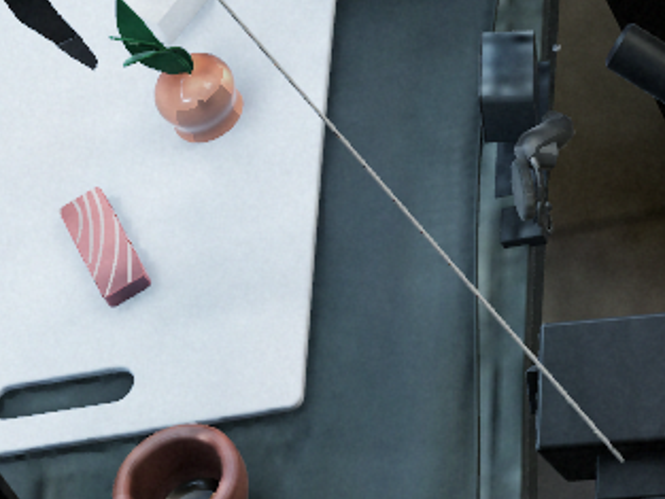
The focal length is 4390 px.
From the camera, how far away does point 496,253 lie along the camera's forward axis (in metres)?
2.262

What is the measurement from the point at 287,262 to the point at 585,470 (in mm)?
639

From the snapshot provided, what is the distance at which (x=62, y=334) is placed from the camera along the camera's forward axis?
7.627ft

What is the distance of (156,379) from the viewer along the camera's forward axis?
2.283 meters

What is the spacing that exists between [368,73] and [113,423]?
9.69 inches

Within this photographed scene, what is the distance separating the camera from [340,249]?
90.55 inches

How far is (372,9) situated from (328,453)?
0.292 meters

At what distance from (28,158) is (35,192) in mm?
26

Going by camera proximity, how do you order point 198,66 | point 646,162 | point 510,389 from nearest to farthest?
point 510,389
point 198,66
point 646,162

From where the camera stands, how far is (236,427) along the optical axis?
2.254 m

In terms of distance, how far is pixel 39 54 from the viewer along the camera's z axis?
245.5cm

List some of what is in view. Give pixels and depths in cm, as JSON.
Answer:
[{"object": "orange toy leafy produce", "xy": [185, 105], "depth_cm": 234.8}, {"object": "small reddish-brown bowl", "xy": [179, 466], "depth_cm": 222.9}, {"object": "toy salmon slice", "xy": [111, 245], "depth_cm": 233.3}]

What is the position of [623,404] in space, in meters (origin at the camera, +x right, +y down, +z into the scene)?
(0.110, 0.058, 1.652)

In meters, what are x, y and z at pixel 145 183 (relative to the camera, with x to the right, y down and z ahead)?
(-0.101, -0.036, 2.368)

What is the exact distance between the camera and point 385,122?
2.342 meters

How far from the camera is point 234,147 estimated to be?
236.0 cm

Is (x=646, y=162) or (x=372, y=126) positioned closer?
(x=372, y=126)

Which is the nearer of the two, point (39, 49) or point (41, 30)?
point (41, 30)
